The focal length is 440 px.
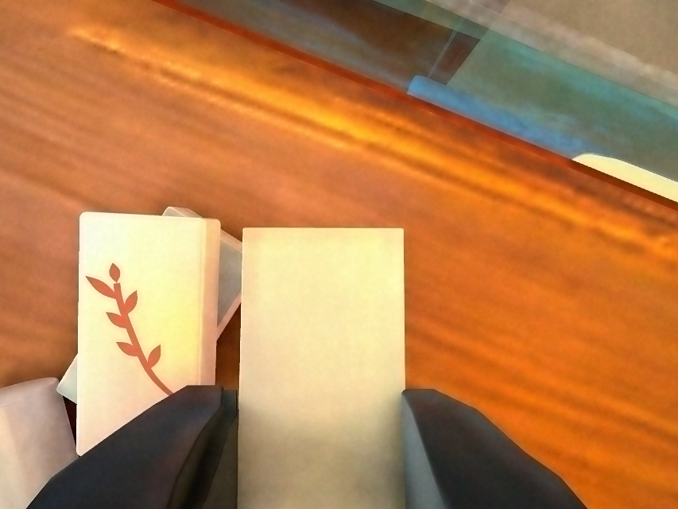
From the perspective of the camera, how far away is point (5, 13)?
0.13m

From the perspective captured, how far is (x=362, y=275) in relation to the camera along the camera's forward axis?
8.1 cm

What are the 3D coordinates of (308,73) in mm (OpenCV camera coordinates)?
(-9, -54, 131)

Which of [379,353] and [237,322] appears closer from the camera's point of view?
[379,353]

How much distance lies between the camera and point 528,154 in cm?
13.3

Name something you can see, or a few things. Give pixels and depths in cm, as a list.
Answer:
- long wooden wedge block (319, 277): 8.1 cm

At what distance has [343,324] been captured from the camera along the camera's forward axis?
0.08m

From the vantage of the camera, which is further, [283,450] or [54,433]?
[54,433]

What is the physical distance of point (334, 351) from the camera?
3.13 inches

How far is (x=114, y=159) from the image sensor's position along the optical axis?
13.3 cm

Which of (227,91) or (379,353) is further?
(227,91)

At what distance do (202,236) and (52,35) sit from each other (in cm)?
8.4

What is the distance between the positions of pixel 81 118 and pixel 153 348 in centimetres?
7.6

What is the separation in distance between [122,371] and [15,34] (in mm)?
105

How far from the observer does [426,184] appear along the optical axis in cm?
13.3

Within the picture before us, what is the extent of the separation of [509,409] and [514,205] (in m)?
0.06

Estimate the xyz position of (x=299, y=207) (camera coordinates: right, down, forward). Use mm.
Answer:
(-12, -14, 134)

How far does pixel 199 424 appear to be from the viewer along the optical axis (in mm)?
69
